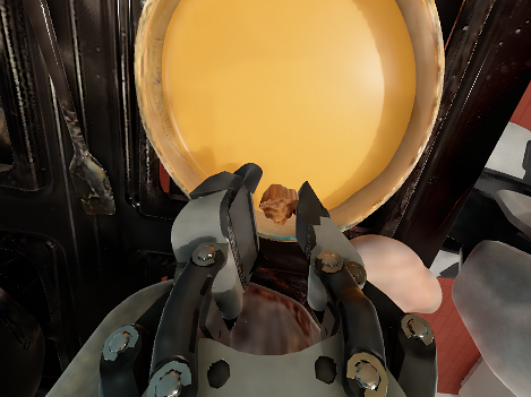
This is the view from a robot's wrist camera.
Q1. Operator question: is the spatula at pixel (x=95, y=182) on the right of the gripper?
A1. No

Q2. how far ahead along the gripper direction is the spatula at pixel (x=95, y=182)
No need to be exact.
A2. 11cm in the pointing direction.

